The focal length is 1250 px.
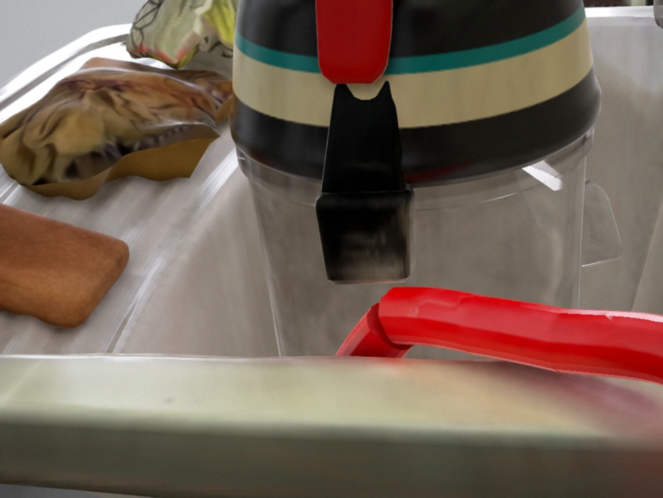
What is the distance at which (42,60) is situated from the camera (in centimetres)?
83.5

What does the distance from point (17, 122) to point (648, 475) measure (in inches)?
17.94

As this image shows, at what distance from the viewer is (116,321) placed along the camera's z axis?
59.7cm

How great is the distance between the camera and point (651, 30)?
2.622 feet

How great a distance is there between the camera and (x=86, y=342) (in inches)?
22.57

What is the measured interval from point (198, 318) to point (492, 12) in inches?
10.24

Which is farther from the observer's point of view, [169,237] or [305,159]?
[169,237]

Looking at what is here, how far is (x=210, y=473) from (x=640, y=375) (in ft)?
0.477

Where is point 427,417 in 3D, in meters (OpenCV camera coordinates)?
(0.031, 0.055, 0.406)

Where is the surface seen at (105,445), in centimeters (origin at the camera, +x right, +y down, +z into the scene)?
(-7.7, 6.7, 42.8)

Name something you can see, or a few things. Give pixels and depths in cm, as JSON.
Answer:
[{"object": "red hose", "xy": [446, 310], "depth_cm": 43.1}, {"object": "brown crumpled cloth", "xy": [116, 112], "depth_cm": 72.6}, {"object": "brown sponge", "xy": [48, 272], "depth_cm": 59.3}]

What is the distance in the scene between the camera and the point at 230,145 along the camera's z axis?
0.784 meters

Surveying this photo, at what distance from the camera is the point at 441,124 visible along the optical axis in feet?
1.548

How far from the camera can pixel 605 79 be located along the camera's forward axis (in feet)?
2.684

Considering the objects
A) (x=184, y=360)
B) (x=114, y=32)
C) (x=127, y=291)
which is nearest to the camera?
(x=184, y=360)

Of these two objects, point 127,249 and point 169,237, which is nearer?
point 127,249

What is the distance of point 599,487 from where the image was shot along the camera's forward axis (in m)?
0.394

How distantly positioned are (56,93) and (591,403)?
0.447 metres
